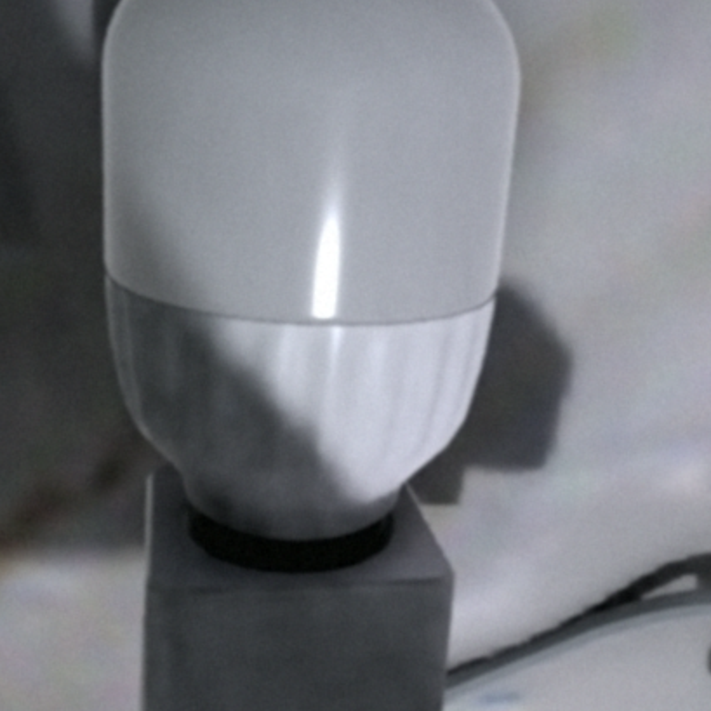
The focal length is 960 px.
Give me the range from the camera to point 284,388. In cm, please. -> Around 10 centimetres.
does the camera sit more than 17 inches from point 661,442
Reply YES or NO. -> NO
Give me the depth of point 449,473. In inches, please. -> About 7 inches.
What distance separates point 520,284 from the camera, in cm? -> The camera is 16 centimetres from point 520,284.
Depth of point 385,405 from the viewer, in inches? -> Roughly 4 inches.
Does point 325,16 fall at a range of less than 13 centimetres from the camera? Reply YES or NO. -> YES
